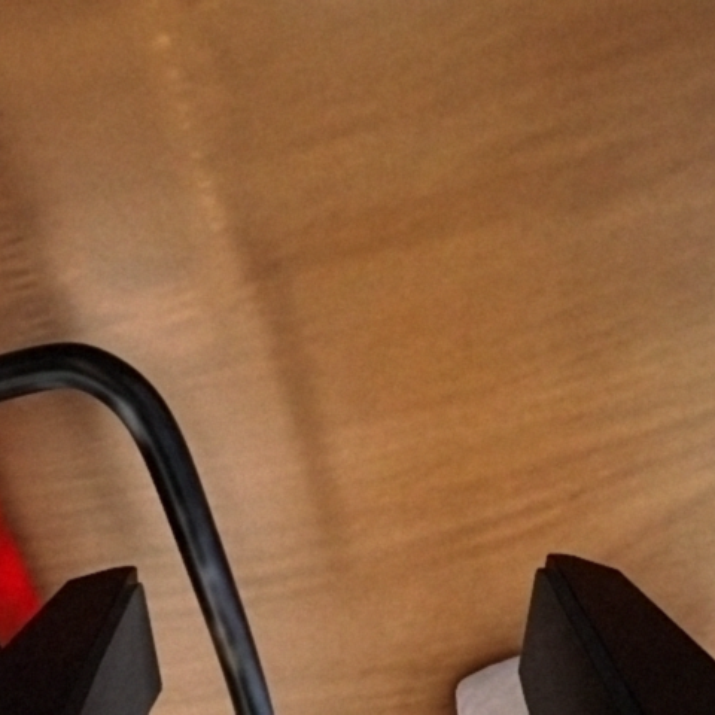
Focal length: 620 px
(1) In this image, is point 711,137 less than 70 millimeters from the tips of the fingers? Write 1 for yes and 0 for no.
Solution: 0
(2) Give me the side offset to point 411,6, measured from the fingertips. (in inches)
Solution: right 0.5 inches
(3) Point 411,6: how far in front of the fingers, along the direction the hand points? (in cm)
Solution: 5.7 centimeters
